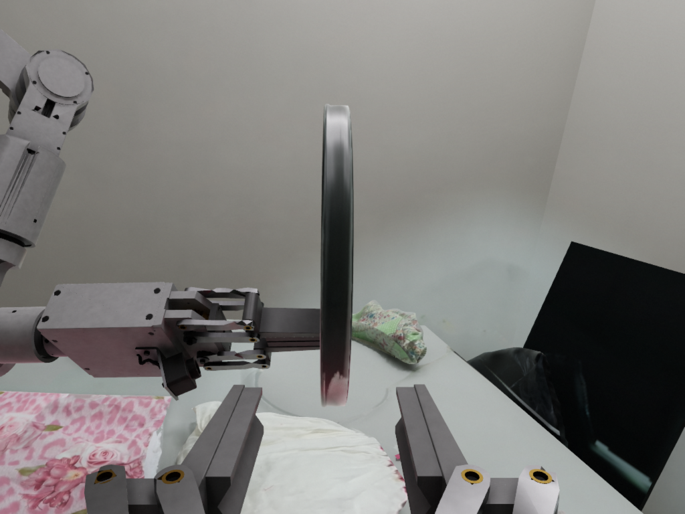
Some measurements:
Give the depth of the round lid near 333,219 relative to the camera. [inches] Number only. 8.2
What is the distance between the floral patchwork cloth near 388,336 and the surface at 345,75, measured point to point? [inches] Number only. 31.0
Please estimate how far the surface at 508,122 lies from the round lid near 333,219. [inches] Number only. 55.3
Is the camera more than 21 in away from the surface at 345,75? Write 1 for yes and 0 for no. 1
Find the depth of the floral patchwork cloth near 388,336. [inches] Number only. 32.4
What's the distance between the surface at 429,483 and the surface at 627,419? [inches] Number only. 33.0
